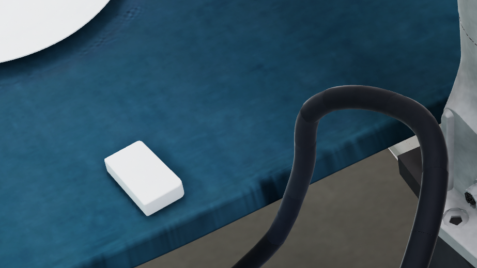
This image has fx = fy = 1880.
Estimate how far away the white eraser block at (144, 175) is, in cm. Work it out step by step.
Physical size ≈ 3.2 cm
Opposite edges: (126, 192), (162, 161)
Apparent size = √((162 - 126)² + (192 - 161)²) = 48 px
Distance from the camera = focal length · physical size / apparent size = 1880 · 3.2 / 48 = 125.3 cm
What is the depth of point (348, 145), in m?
1.276
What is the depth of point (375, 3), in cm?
136.6
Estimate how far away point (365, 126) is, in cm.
127.8
